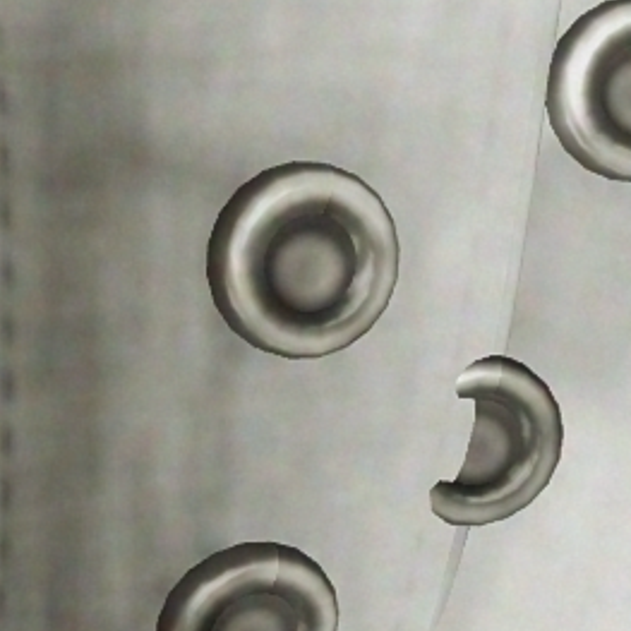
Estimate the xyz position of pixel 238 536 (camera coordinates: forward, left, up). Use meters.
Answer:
(0.072, 0.004, -0.010)

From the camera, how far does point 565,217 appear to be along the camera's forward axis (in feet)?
0.255

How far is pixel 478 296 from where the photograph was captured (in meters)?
0.076

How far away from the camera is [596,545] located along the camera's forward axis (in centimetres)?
8.2

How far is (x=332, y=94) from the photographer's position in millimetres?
70

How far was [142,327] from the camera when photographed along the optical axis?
0.225ft

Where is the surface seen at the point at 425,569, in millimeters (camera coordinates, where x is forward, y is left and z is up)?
(79, -6, -13)

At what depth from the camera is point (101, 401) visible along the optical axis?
68mm

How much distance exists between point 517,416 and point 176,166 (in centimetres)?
2.2

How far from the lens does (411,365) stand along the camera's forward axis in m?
0.075

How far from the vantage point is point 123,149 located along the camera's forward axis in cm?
6.7

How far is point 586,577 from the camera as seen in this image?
0.269 feet

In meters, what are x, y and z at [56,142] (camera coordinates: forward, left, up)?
(0.066, 0.011, 0.007)

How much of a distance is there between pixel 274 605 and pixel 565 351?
0.064ft
